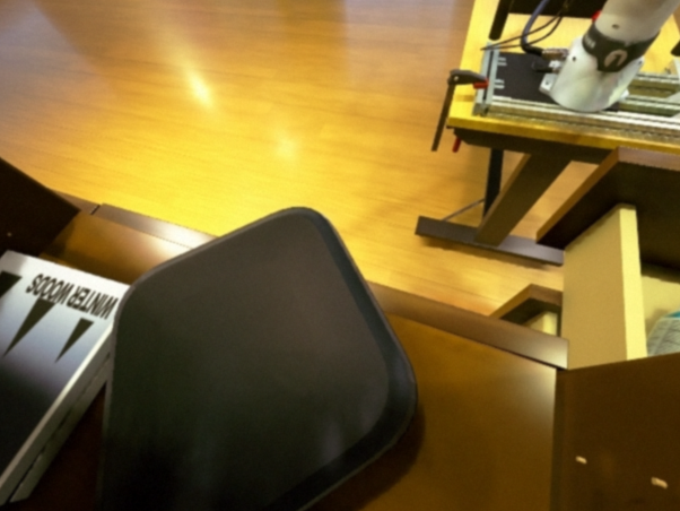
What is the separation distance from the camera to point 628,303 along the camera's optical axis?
19.1cm

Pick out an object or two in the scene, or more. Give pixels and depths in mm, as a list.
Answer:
- black case [243, 417]: 100 mm

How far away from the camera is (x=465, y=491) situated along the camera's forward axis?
11.7 centimetres

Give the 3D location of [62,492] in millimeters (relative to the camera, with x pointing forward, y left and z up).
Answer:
(136, 130, -111)

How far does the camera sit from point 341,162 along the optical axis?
1699 mm

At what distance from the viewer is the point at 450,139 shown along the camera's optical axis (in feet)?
5.506

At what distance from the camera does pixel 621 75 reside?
58.7 cm

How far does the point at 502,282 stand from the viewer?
4.097 ft

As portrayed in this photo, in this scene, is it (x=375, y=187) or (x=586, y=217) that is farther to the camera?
(x=375, y=187)

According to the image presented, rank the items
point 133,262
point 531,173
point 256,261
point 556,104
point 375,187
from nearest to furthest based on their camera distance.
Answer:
point 256,261 < point 133,262 < point 556,104 < point 531,173 < point 375,187

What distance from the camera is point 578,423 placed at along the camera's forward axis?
11.7cm

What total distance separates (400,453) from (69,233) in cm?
26.3

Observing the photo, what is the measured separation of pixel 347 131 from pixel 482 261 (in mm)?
1156

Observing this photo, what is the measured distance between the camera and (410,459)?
0.408 ft

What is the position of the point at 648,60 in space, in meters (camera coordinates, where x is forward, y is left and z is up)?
(0.778, -0.879, 0.554)

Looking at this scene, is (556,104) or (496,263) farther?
(496,263)

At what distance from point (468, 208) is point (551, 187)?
49.3 cm

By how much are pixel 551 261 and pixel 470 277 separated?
1.054 feet
